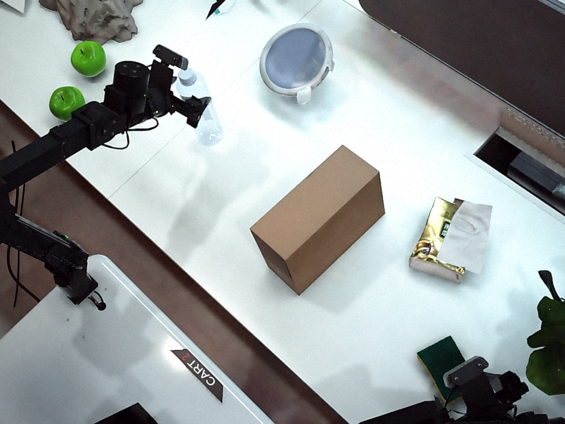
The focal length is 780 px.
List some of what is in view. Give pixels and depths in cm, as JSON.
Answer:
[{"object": "tissue pack", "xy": [459, 236], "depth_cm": 144.0}, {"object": "round food container", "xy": [302, 60], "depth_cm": 163.8}, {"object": "green apple", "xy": [85, 61], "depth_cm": 175.6}, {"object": "brown box", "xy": [303, 248], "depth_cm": 137.8}]

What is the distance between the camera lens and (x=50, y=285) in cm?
244.2

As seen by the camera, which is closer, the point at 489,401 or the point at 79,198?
the point at 489,401

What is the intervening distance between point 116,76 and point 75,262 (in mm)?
361

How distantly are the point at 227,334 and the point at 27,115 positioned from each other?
0.88 meters

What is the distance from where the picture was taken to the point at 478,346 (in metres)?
1.42

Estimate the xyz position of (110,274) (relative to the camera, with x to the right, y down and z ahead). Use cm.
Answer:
(-35.0, 12.7, 158.0)

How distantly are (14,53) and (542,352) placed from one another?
4.536 feet

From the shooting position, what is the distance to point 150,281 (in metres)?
2.40

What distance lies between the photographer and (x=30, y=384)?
1.50 meters

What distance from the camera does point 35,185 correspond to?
2615 mm

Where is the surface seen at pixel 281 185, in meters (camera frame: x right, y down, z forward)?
(-0.002, -0.054, 1.616)

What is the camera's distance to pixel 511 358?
4.586ft

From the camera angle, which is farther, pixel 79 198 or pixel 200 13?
pixel 79 198

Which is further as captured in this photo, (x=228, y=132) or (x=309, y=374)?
(x=228, y=132)

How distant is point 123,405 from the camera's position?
57.37 inches

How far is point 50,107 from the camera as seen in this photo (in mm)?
1718

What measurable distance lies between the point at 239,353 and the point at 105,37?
0.97m
